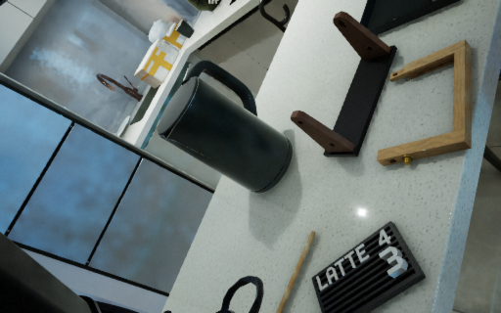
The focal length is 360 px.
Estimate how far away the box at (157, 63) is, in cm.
224.4
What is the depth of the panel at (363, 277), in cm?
45.0
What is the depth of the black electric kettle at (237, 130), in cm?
67.8
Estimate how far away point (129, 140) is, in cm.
207.7
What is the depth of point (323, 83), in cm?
75.3
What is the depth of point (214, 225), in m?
0.816
